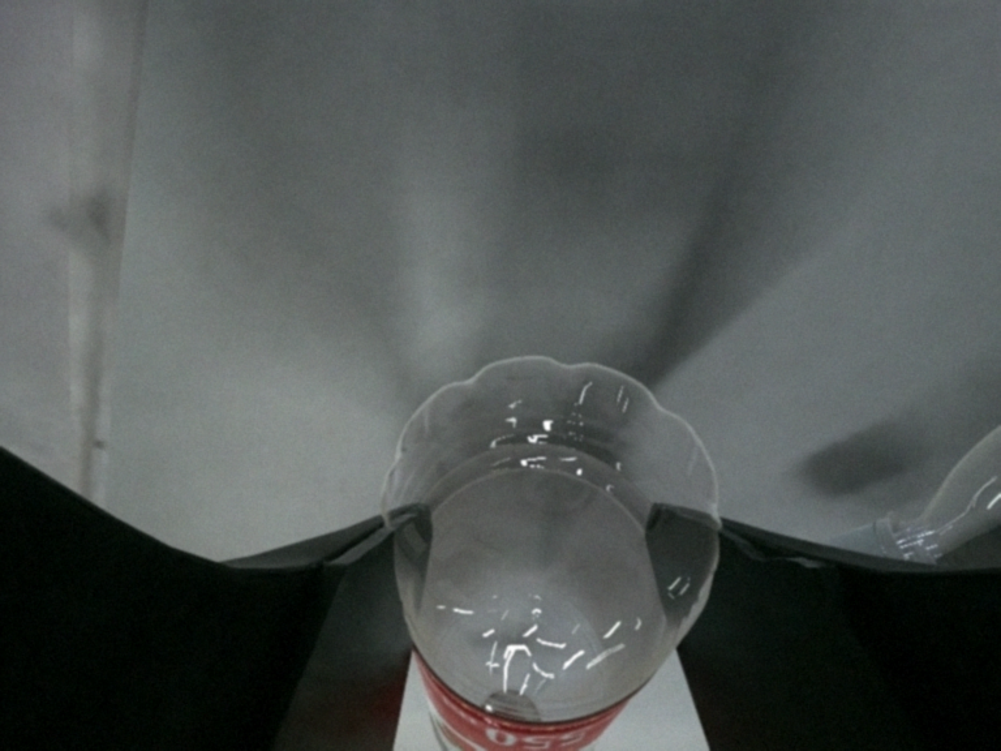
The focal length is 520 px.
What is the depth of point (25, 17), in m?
0.08
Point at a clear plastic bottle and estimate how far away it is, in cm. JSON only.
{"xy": [525, 595], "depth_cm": 7.7}
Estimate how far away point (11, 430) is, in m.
0.14
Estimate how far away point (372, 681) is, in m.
0.08
